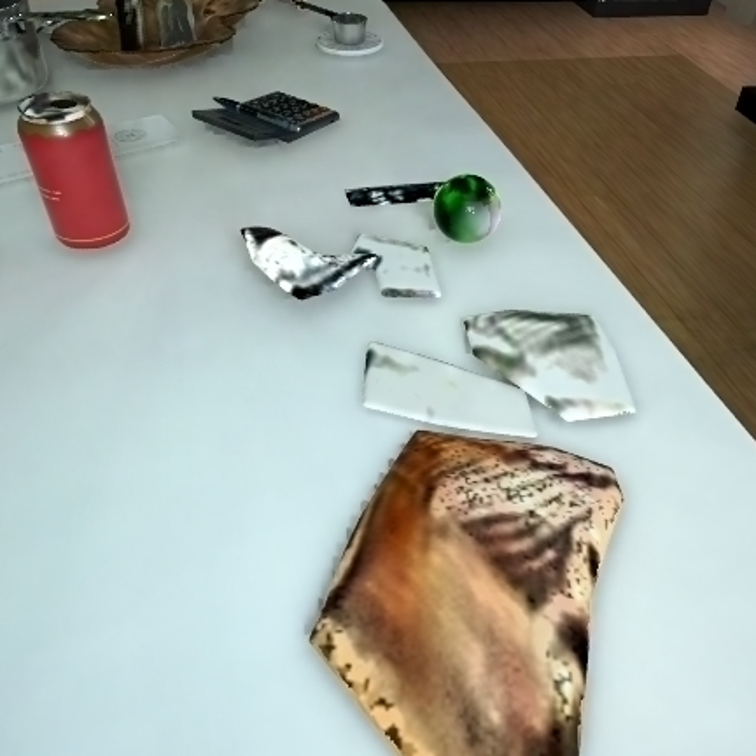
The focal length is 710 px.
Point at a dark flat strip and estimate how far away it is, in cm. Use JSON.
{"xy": [419, 191], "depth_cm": 74.9}
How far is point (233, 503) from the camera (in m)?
0.445
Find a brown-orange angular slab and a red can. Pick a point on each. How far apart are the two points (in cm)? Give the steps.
Brown-orange angular slab: at (438, 634), depth ≈ 36.9 cm
Red can: at (55, 140), depth ≈ 57.0 cm
Gap across the image ≈ 44.3 cm
Depth gap = 57.0 − 36.9 = 20.1 cm
Distance = √(gap across the image² + depth gap²) = √(44.3² + 20.1²) = 48.6 cm
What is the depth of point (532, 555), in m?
0.407
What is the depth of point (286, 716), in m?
0.351
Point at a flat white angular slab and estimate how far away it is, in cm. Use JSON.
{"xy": [573, 384], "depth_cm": 52.3}
